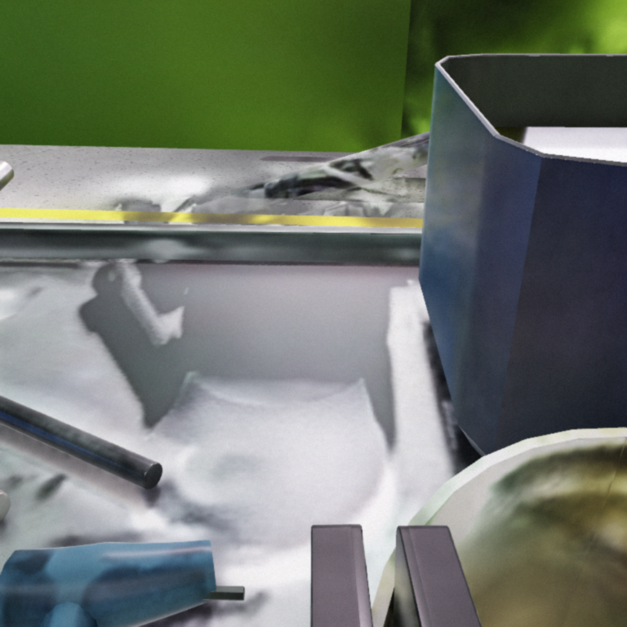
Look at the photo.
Input: What is the depth value of the spot at pixel 447,142? Tell me briefly.
Output: 25.6 cm.
Input: Tell me if the long dark rod near 73,442 is beyond 10 cm from the camera. True or false?
Output: True
Input: Next: the spot at pixel 471,202 or the spot at pixel 513,613, which is closer to the camera? Tell me briefly.
Output: The spot at pixel 513,613 is closer.
Input: Camera distance of the spot at pixel 623,529? Tell me briefly.
Output: Somewhere near 12.1 cm.
Input: So how far away from us is the spot at pixel 546,517 in this picture? Tell me briefly.
Output: Approximately 11.9 cm.
Input: Estimate the distance from the camera to the spot at pixel 591,199. Tell me briefly.
Output: I'd estimate 17.0 cm.
Input: dist the long dark rod near 73,442 to the spot at pixel 546,517? Tell me briefly.
Output: About 17.4 cm, straight-line.
